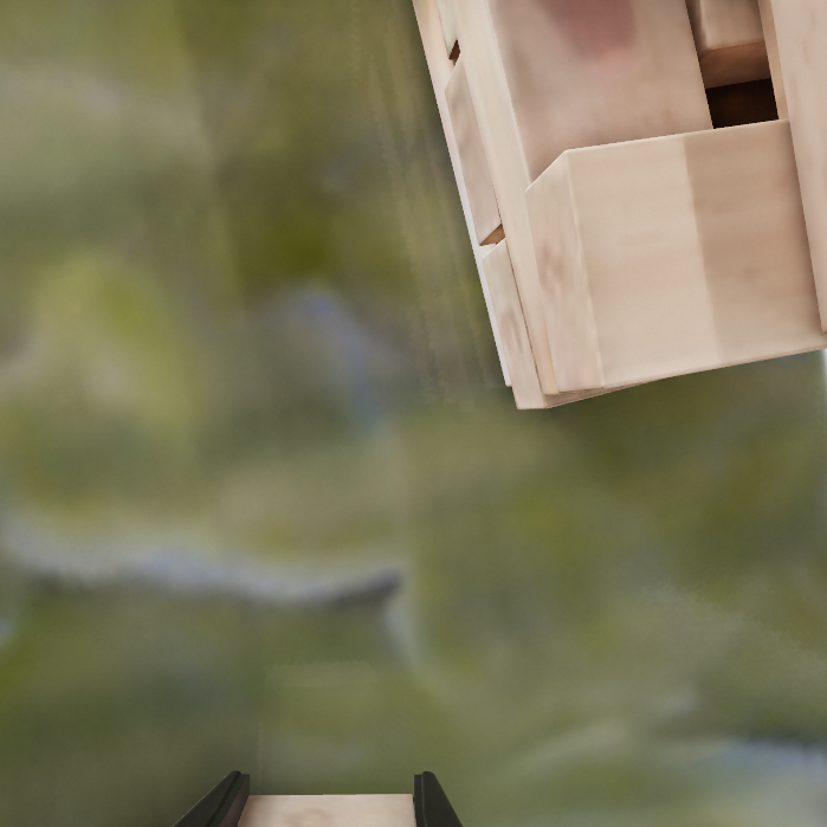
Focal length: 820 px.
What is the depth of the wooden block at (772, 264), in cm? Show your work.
Real size ≈ 2.4 cm
Endpoints: (746, 124), (789, 355)
Size in the image = √((789 - 746)² + (355 - 124)²) = 235 px
Depth = focal length · real size / size in the image = 820 · 2.4 / 235 = 8.4 cm
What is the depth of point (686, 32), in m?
0.10
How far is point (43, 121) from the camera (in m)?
0.13
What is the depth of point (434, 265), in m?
0.14
